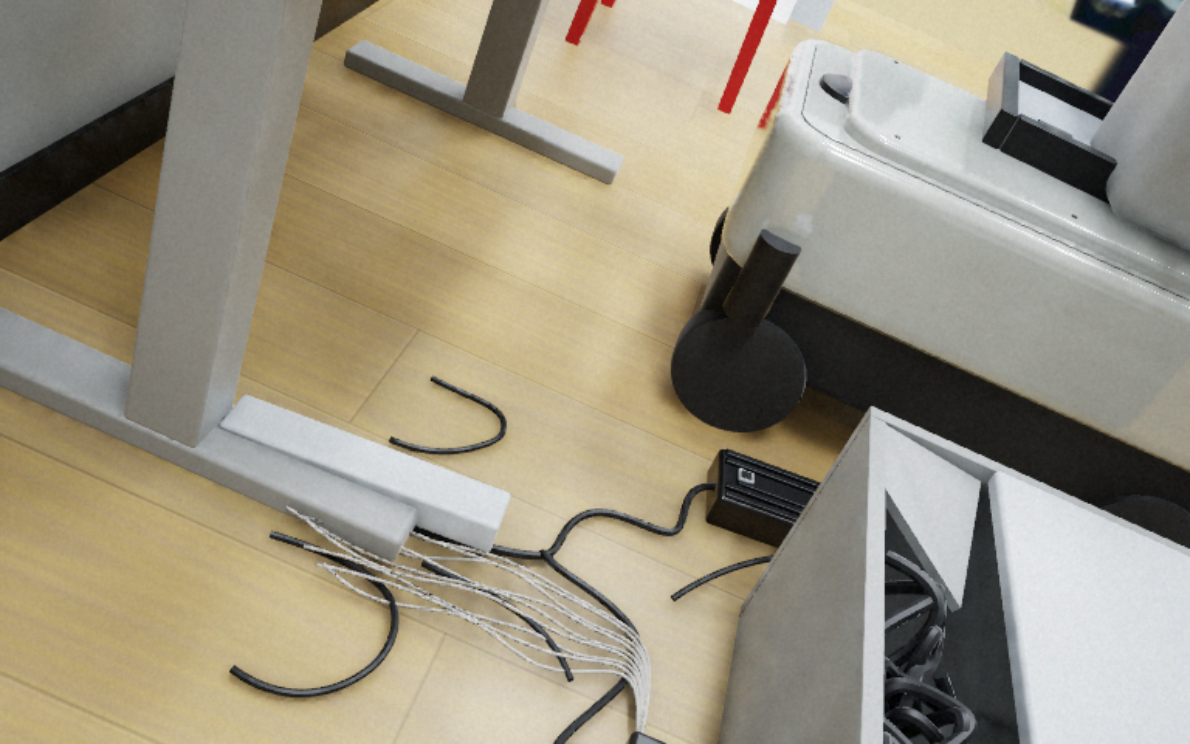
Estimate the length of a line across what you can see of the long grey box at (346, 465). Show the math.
Physical size ≈ 27.0 cm
Edge pixels: (223, 419), (500, 523)
Size in the image = √((500 - 223)² + (523 - 419)²) = 296 px
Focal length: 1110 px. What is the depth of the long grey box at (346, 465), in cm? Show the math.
Distance = focal length · physical size / size in the image = 1110 · 27.0 / 296 = 101.2 cm
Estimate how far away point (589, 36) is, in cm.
231.3
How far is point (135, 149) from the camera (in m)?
1.36
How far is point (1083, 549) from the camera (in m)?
0.90
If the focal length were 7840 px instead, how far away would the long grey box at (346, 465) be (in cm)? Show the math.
Distance = focal length · physical size / size in the image = 7840 · 27.0 / 296 = 715.1 cm
